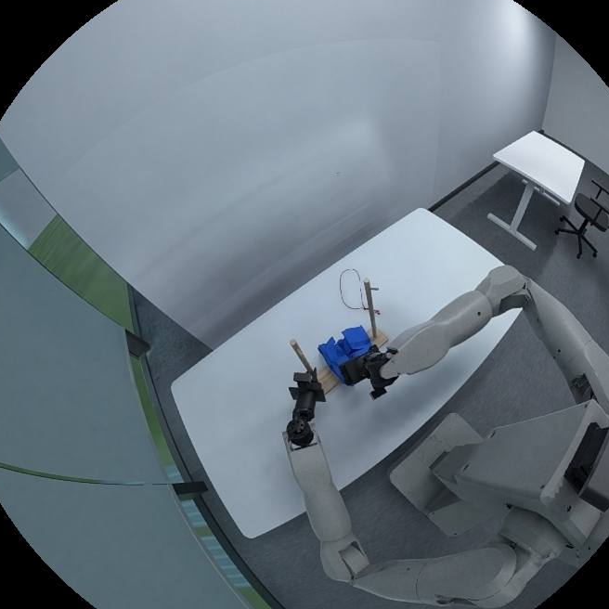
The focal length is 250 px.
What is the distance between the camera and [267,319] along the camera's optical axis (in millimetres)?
1092

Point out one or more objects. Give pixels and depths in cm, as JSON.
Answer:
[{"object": "wooden rack", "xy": [372, 334], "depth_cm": 92.6}]

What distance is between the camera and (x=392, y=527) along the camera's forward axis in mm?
1018

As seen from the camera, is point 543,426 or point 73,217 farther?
point 73,217

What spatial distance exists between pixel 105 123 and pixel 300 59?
31.67 inches

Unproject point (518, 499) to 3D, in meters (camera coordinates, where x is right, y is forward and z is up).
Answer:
(0.341, 0.214, -0.314)

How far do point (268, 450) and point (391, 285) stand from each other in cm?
82.0

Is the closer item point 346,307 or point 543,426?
point 543,426

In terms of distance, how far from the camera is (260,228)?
4.135 feet

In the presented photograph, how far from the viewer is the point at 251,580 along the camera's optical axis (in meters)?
0.928

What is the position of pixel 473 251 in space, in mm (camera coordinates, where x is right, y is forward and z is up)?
(818, 1026, 267)

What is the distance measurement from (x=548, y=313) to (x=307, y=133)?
118.6 cm

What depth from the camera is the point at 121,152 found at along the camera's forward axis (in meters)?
0.629

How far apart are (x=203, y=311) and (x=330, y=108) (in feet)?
4.175

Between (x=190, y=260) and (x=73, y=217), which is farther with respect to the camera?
(x=190, y=260)

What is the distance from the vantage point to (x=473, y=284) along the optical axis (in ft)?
3.083

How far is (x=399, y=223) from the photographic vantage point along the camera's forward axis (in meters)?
1.216

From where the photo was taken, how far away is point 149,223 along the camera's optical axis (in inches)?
34.72
